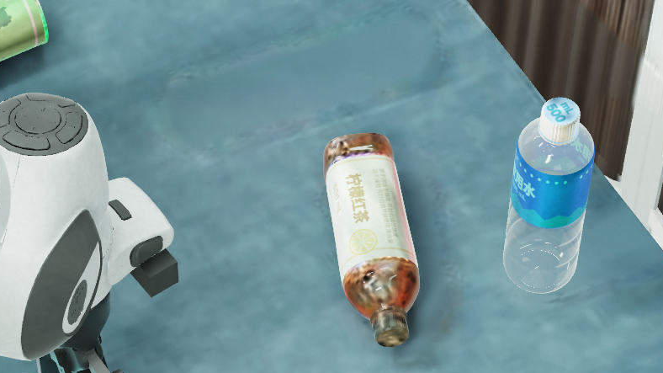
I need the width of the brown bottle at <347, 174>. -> 0.2 feet
